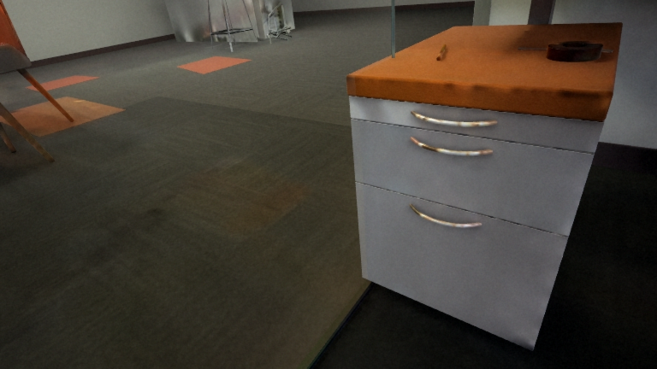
1. Find the real distance, not the image one, between the pedestal at 482,218 and the point at 444,280.
a. 19.1 centimetres
b. 38.0 centimetres
c. 9.7 centimetres
d. 4.9 centimetres
a
2. The point at 375,107 vs the point at 647,166: is the first one farther from the camera?
a. Yes
b. No
b
3. How far off is the pedestal at 482,218 from whoever took this picture?
a. 30.2 centimetres
b. 61.9 centimetres
b
4. Compute the norm of the vector from the point at 360,328 to the point at 591,172.
a. 182.4 centimetres
b. 38.0 centimetres
c. 108.1 centimetres
d. 64.1 centimetres
c
5. depth of the point at 559,366
a. 43.9 centimetres
b. 69.6 centimetres
c. 110.5 centimetres
d. 175.2 centimetres
b
6. Between the point at 444,280 and the point at 585,1, which is further from where the shot was taken?
a. the point at 585,1
b. the point at 444,280
a
7. How far into the scene is the point at 591,172, counting from the camera?
a. 332.2 centimetres
b. 533.7 centimetres
c. 206.8 centimetres
d. 128.7 centimetres
d
8. From the camera, how far is the point at 360,328?
a. 160.6 centimetres
b. 81.7 centimetres
b
